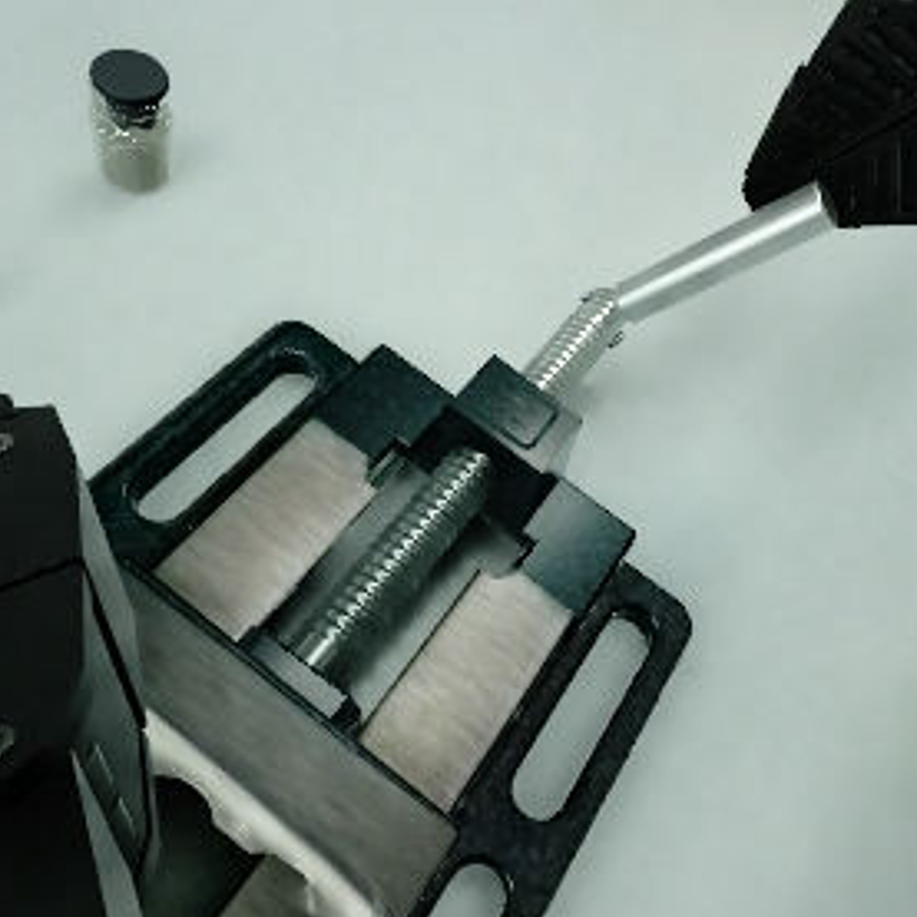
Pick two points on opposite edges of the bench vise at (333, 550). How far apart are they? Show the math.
Physical span ≈ 13.7 cm
Endpoints: (131, 443), (648, 717)
Span in the image = √((648 - 131)² + (717 - 443)²) = 585 px
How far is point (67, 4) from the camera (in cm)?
26.7
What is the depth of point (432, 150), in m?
0.28
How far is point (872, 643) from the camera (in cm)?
24.2
